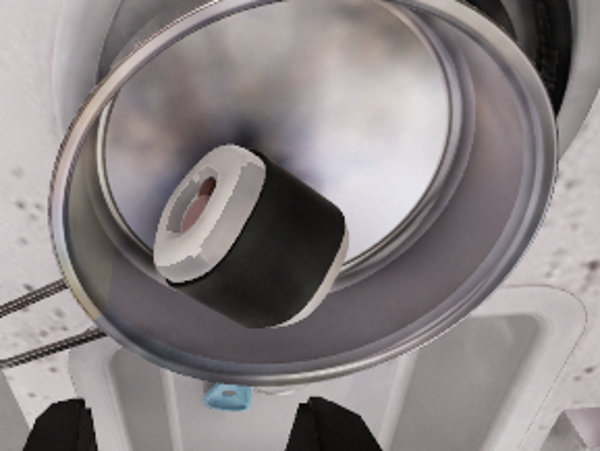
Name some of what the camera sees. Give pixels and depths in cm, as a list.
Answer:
- silver metal pot (279, 40): 12.5 cm

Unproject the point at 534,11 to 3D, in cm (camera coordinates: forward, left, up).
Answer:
(14.3, -4.5, 4.4)

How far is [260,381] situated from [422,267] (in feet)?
0.160

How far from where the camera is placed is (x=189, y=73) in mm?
125

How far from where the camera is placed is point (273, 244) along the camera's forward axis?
11.7cm

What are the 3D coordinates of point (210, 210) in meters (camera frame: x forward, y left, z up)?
(0.114, 0.019, 0.003)

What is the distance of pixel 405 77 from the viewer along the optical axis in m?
0.137

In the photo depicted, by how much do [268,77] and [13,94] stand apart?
65 millimetres

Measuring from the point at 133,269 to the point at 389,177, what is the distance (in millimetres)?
67

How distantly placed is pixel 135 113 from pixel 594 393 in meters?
0.227

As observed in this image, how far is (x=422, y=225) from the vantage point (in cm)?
16.0

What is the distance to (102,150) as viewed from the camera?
13.1 cm

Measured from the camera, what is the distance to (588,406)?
275 mm

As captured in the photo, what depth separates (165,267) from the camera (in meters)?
0.120

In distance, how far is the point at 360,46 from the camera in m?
0.130
